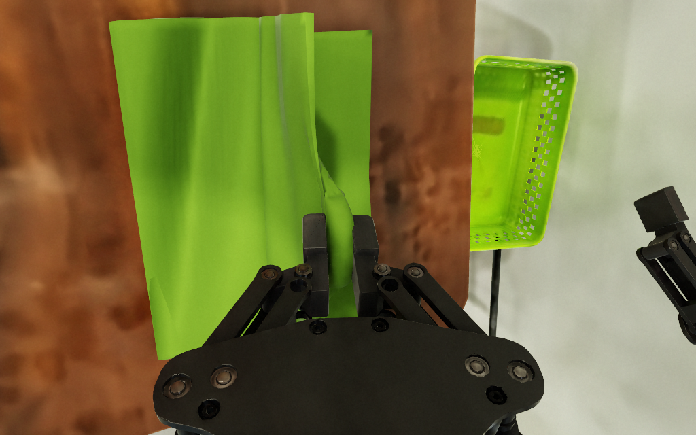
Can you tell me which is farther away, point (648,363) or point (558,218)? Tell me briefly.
It's point (558,218).
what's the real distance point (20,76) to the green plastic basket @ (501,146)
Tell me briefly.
Around 0.638 meters.
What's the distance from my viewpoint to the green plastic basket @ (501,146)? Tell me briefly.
Roughly 0.706 meters from the viewpoint.
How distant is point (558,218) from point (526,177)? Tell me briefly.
It's about 0.134 meters.
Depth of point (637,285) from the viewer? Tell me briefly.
Roughly 0.670 meters from the viewpoint.
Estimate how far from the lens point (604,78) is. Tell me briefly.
The depth is 0.650 meters.
